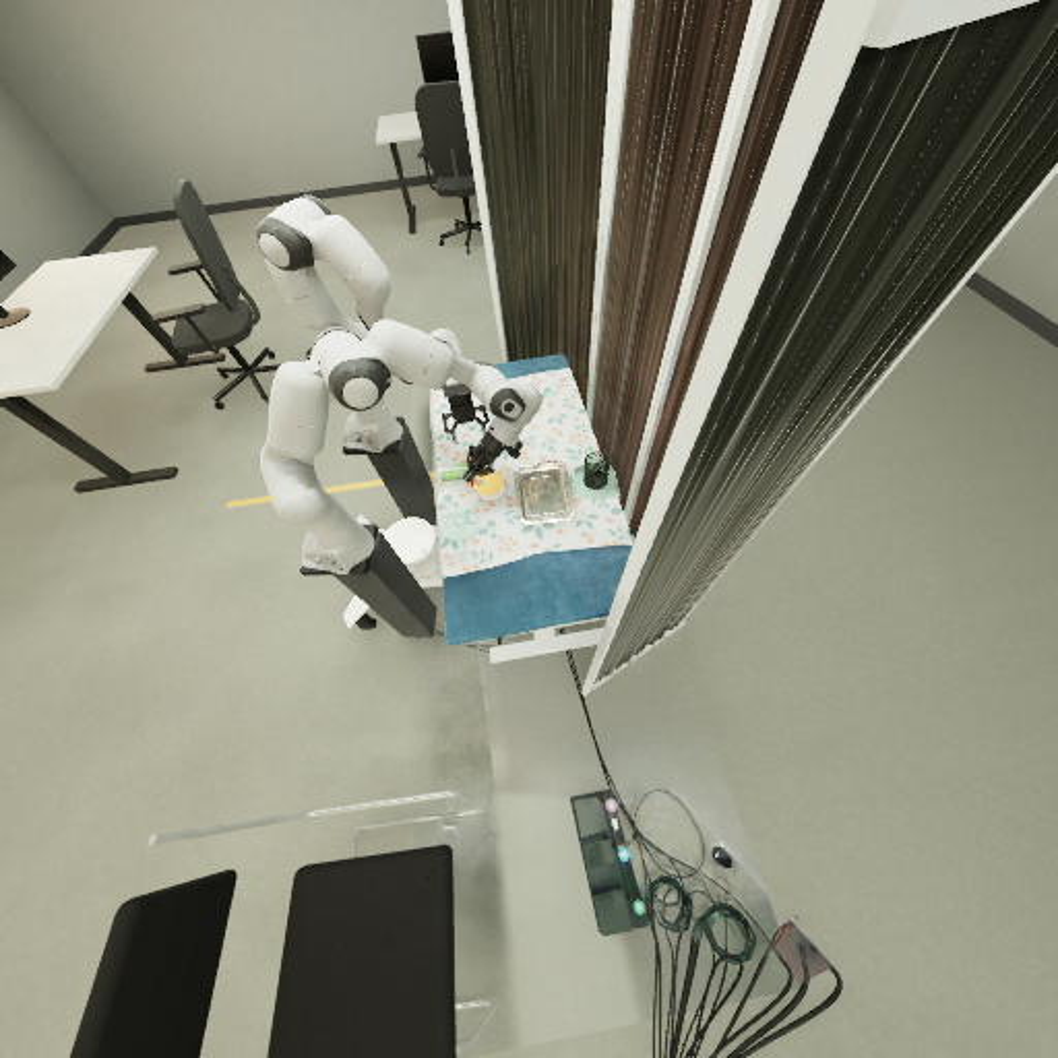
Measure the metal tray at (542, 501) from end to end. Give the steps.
Physical span ≈ 18.8 cm
Endpoints: (516, 495), (572, 489)
Apparent span = √((572 − 516)² + (495 − 489)²) = 56 px
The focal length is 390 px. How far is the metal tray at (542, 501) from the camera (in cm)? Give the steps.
Depth = focal length × physical span / apparent span = 390 × 18.8 / 56 = 130.9 cm
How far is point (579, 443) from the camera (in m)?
1.449
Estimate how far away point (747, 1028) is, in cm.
115.1
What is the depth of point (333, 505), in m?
1.036
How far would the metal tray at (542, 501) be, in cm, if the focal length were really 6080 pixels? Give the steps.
Depth = focal length × physical span / apparent span = 6080 × 18.8 / 56 = 2041.1 cm
